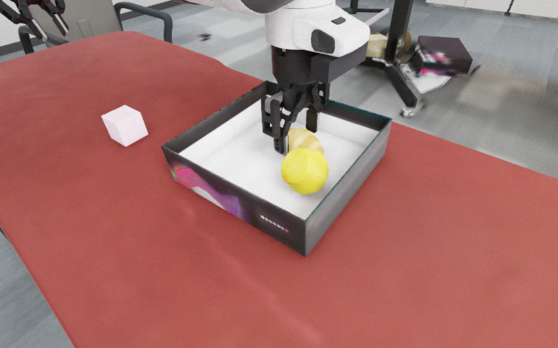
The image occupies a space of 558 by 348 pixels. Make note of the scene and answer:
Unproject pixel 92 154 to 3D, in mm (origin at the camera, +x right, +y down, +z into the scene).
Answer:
(-335, -35, 562)

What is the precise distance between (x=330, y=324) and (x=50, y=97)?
0.786 meters

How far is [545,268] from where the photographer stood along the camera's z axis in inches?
14.52

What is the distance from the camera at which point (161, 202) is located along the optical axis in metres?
0.467

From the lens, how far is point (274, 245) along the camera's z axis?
0.403 m

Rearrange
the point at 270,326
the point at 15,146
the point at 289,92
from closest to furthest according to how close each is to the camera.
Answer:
the point at 270,326 < the point at 289,92 < the point at 15,146

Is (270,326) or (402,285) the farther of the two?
(402,285)

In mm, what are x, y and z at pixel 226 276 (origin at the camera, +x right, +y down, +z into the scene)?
(-62, 122, 373)

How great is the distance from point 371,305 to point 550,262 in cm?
22.8

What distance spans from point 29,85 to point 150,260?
69.7 centimetres

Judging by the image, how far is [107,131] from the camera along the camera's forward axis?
615mm

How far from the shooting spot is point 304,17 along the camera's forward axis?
355 millimetres

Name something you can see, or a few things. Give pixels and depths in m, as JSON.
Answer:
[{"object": "pink cube", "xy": [122, 124], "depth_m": 0.553}, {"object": "yellow rounded block", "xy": [297, 165], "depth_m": 0.436}]

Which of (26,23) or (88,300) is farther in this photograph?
(26,23)

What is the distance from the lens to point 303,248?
1.238ft

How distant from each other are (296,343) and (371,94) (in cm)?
219.6

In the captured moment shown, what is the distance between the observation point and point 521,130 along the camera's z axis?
1.875m

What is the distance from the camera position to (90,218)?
0.448 metres
